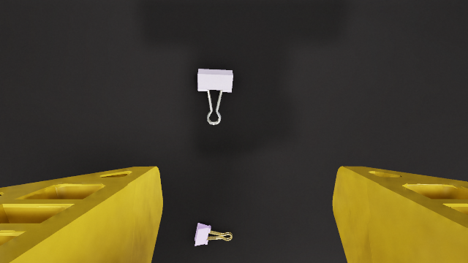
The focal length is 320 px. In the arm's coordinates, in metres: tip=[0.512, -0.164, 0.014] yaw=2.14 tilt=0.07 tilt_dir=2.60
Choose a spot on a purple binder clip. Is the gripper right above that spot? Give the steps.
Purple binder clip: at (219, 82)
Where the gripper would land: (230, 83)
Error right in the image ~ -0.006 m
Error up in the image ~ 0.002 m
Image right, in the arm's axes = (cos(yaw), sin(yaw)) = (cos(2.14), sin(2.14)) = (-0.539, 0.842)
Image up, in the arm's axes = (-sin(yaw), cos(yaw)) = (-0.842, -0.539)
Move = error right * image right + error up * image up = -0.006 * (-0.539, 0.842) + 0.002 * (-0.842, -0.539) = (0.002, -0.006) m
New position = tip + move = (0.512, -0.164) + (0.002, -0.006) = (0.514, -0.170) m
Length of the move = sqrt(0.002**2 + (-0.006)**2) = 0.006 m
Lined up (within 0.02 m)? 0.006 < 0.02, so yes
